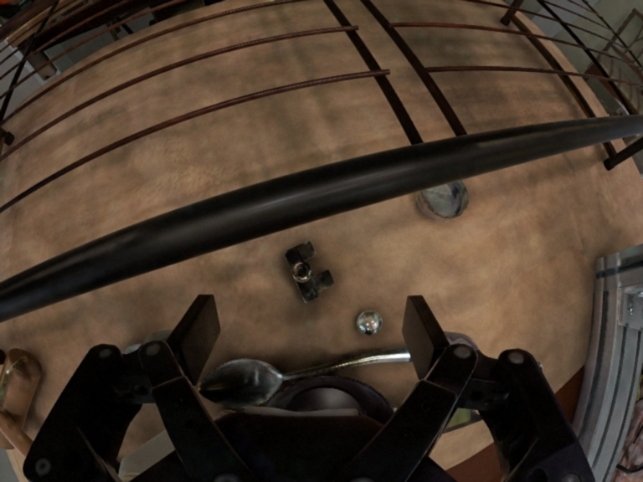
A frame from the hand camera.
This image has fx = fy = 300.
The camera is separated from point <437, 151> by 3.1 in.
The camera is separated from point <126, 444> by 6.6 in.
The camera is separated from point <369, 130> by 9.9 in.
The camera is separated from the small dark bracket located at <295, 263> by 7.7 in.
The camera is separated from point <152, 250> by 2.6 in.
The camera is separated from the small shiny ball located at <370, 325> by 7.8 in.
